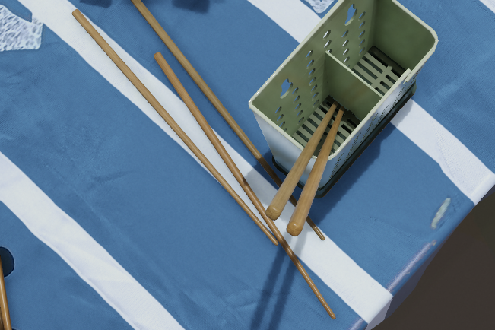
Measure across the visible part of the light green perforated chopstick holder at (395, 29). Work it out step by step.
Real span ≈ 14.6 cm
Edges: (274, 157), (405, 7)
Span in pixels = √((405 - 274)² + (157 - 7)²) = 199 px
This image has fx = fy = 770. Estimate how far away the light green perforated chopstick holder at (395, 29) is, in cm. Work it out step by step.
Depth = focal length × real span / span in pixels = 770 × 14.6 / 199 = 56.5 cm
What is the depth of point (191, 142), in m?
0.642
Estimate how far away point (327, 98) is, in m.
0.630
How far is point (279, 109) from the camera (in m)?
0.560
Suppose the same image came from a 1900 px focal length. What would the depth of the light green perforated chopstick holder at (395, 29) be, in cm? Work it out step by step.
Depth = focal length × real span / span in pixels = 1900 × 14.6 / 199 = 139.4 cm
